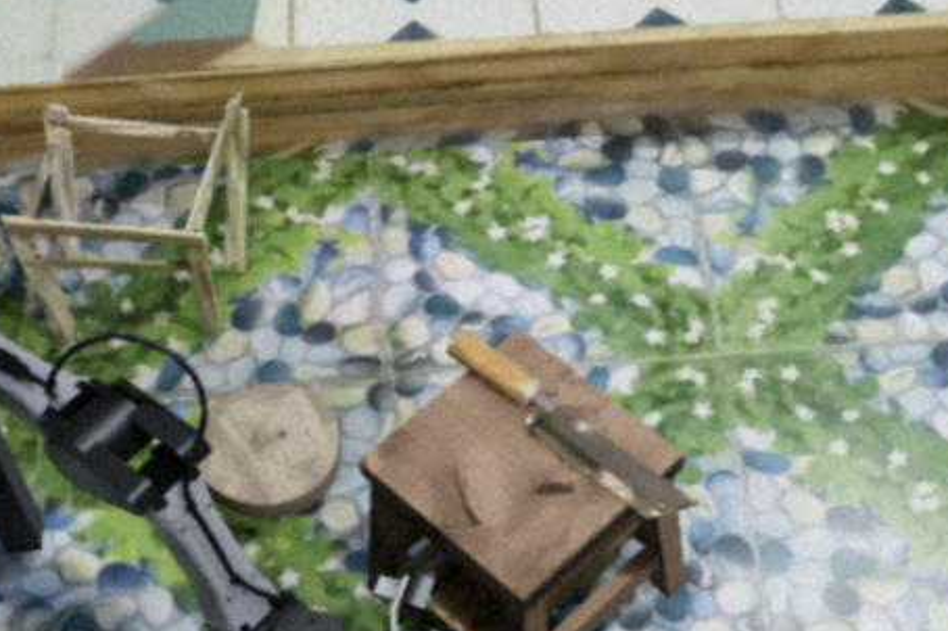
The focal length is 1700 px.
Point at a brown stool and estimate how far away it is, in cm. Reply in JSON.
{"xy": [531, 546], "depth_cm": 170.8}
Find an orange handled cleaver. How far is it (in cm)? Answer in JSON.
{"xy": [516, 381], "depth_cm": 178.2}
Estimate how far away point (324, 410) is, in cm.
208.6
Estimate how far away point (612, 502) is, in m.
1.736
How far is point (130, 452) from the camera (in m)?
1.540
